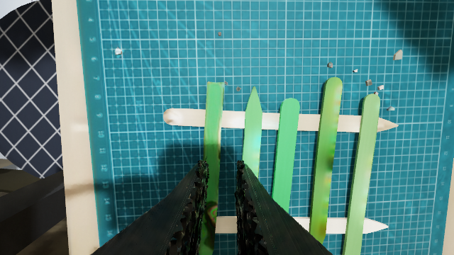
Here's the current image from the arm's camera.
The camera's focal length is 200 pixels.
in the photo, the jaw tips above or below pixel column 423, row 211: Above
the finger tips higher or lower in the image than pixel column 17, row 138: Lower
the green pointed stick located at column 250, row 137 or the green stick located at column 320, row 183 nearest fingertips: The green pointed stick
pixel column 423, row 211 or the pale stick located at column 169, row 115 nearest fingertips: The pale stick located at column 169, row 115
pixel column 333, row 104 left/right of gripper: Right
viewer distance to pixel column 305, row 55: 4 inches
